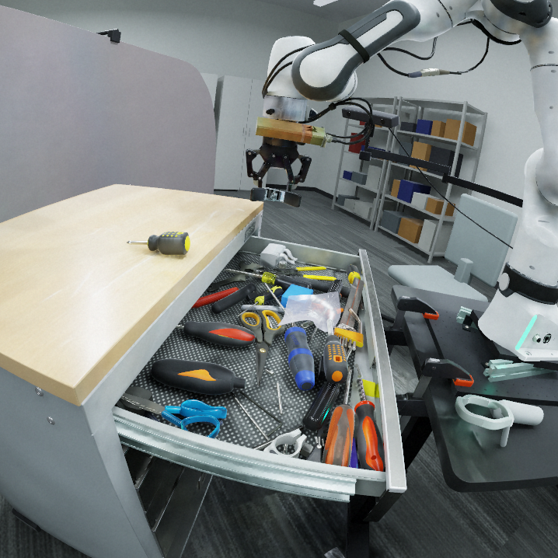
The distance from the camera to the spot at pixel (54, 111) is 29.7 inches.
Checking the spot at pixel (508, 482) against the spot at pixel (191, 552), the one with less depth is the spot at pixel (508, 482).
Of the spot at pixel (31, 233) and the drawer at (155, 472), the one with the larger depth is the spot at pixel (31, 233).
Measured in 3D, the distance from the spot at pixel (371, 371) to the drawer at (155, 472) is 13.7 inches.
The photo places the blue handled scissors at (199, 407) at a depth of 14.3 inches.
The scene depth at the spot at pixel (502, 528) is 32.0 inches.
